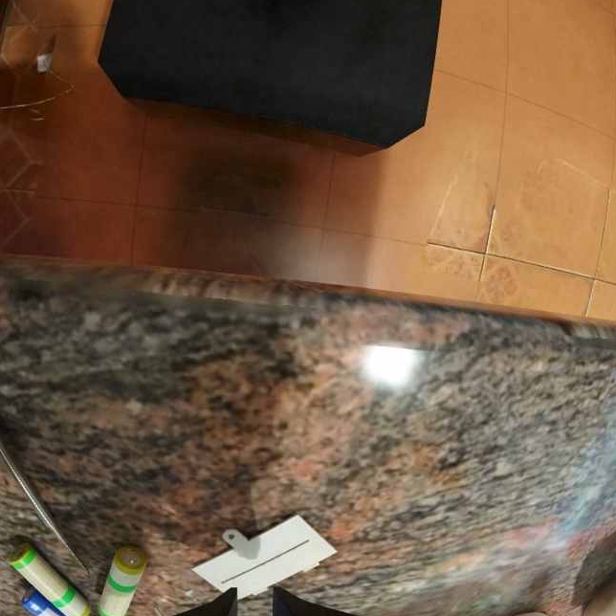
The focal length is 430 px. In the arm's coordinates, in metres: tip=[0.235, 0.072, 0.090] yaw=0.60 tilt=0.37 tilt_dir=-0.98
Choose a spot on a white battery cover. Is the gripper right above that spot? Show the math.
White battery cover: at (243, 573)
Going straight down, the gripper lands at: (254, 563)
Error right in the image ≈ -0.005 m
Error up in the image ≈ -0.007 m
Image right, in the arm's axes = (cos(yaw), sin(yaw)) = (cos(0.60), sin(0.60)) = (0.825, 0.565)
Image up, in the arm's axes = (-sin(yaw), cos(yaw)) = (-0.565, 0.825)
Move = error right × image right + error up × image up = -0.005 × (0.825, 0.565) + (-0.007) × (-0.565, 0.825) = (0.000, -0.009) m
Target = tip + move = (0.235, 0.072) + (0.000, -0.009) = (0.235, 0.063) m
Length of the move = √(0.000² + (-0.009)²) = 0.009 m
Lined up (within 0.02 m)? 0.009 < 0.02, so yes
